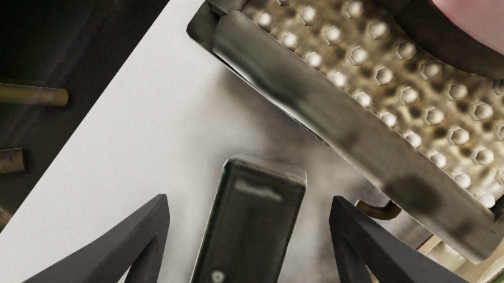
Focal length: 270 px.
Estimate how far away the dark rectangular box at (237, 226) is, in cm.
11.0
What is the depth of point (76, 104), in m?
0.521
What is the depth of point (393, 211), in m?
0.112
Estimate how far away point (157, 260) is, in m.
0.095
